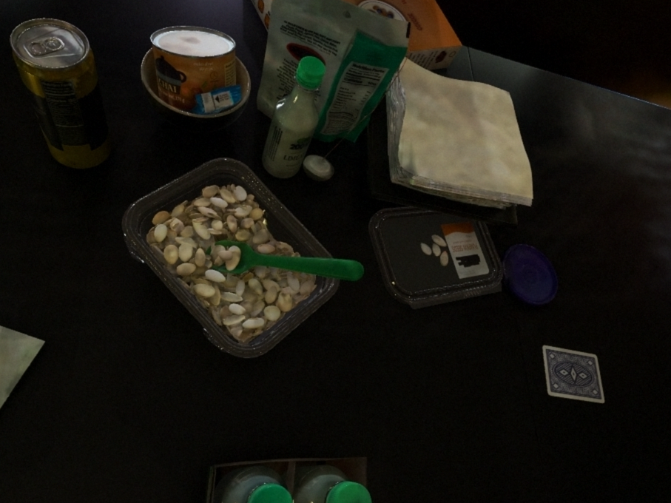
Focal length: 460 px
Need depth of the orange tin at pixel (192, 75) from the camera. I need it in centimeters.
48.2 centimetres

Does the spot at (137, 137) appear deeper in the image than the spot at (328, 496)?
Yes

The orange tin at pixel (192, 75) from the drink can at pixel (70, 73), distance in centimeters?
12.1 centimetres

